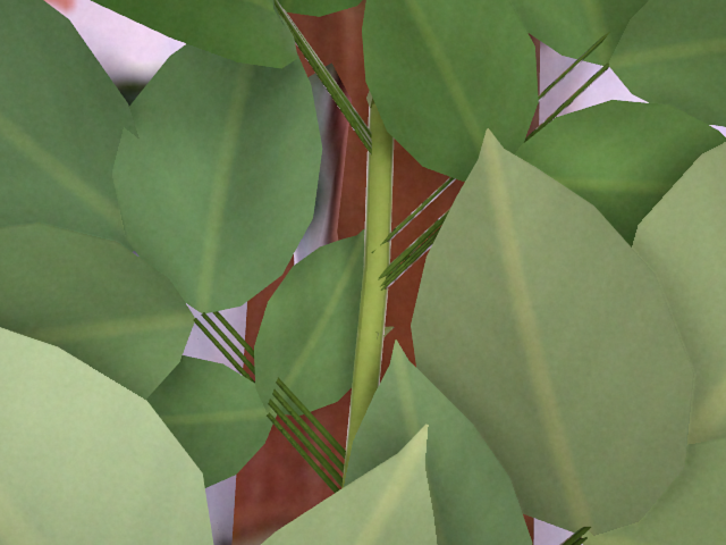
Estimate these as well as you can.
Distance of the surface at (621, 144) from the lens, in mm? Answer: 65 mm
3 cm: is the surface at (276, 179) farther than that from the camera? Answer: Yes
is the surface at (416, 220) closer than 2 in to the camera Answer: No
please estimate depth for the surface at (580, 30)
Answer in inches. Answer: 2.9 in
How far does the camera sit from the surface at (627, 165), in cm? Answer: 6.6 cm
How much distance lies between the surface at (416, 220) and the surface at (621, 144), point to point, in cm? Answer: 6.0 cm
